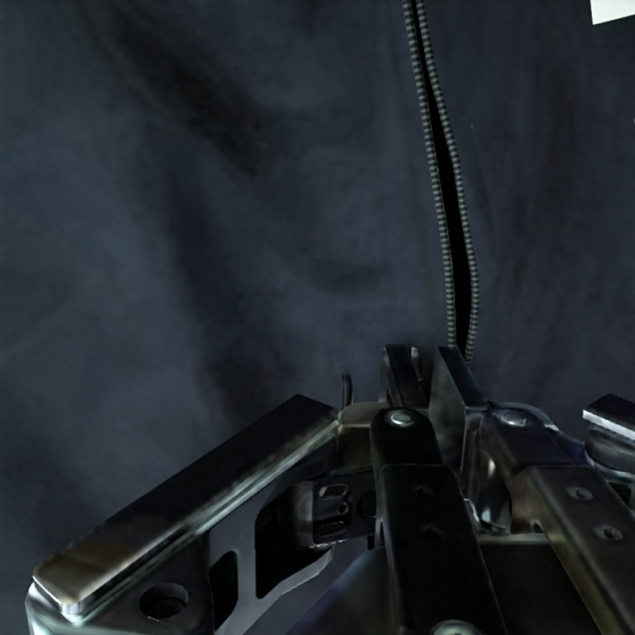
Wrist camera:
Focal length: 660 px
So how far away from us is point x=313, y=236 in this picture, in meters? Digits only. 0.167
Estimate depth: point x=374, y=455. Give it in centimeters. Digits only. 11.6
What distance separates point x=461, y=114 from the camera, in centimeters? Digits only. 15.1
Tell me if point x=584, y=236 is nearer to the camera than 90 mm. No
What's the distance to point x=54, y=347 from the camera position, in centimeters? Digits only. 15.5
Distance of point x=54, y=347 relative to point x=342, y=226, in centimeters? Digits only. 7.5
